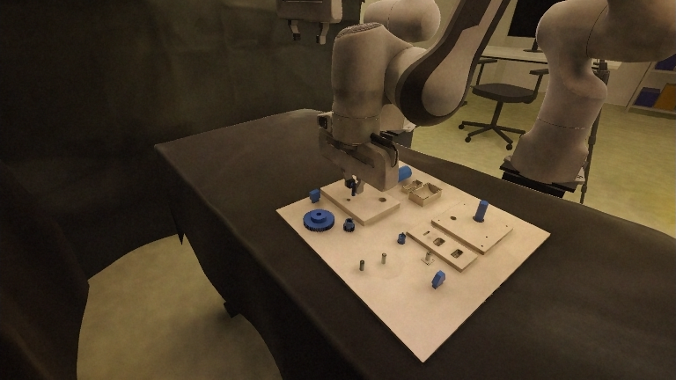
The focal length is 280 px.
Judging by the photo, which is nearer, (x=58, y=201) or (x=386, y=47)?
(x=386, y=47)

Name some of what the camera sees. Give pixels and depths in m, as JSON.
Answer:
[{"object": "large blue gear", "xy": [318, 224], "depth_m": 0.541}]

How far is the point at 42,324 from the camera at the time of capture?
0.92 m

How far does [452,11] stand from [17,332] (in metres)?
1.22

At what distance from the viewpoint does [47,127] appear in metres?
1.14

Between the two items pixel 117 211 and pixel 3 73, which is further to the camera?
pixel 117 211

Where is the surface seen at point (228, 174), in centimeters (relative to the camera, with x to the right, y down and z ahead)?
(-28.6, -4.0, 73.6)

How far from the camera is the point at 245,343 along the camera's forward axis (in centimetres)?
110.9

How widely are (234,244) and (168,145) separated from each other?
1.720 ft

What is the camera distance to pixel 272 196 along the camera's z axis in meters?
0.65

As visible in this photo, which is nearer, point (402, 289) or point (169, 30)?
point (402, 289)

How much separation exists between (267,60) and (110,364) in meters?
1.49

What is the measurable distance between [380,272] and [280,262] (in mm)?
169

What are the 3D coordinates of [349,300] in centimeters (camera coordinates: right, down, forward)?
(1.6, 16.5, 42.1)

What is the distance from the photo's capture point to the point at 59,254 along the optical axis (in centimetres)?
111.9

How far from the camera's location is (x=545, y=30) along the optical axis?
0.63m

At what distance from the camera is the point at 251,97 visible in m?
1.52

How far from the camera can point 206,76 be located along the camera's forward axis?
1.34 metres
